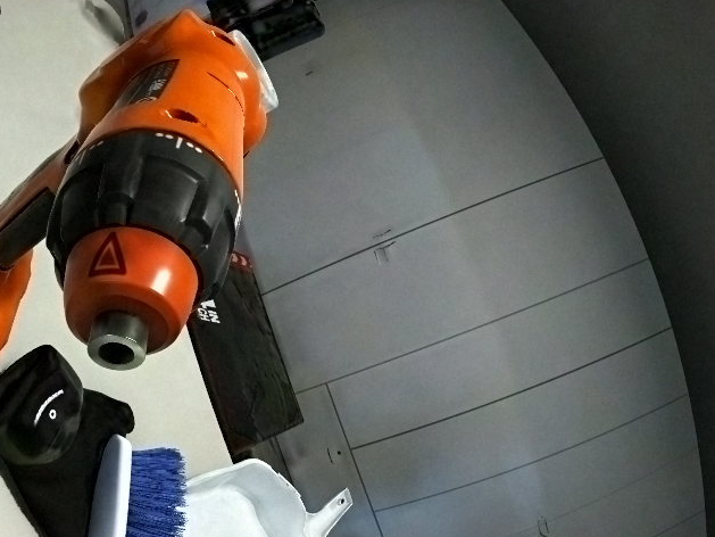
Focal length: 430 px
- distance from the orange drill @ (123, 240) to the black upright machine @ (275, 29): 0.640 metres
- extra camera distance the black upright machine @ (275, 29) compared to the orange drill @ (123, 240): 0.515 metres
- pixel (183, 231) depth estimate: 0.083 metres
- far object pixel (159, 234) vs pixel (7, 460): pixel (7, 460)
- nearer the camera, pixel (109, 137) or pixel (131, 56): pixel (109, 137)
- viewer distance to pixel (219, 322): 1.319 metres
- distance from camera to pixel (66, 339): 0.295 metres
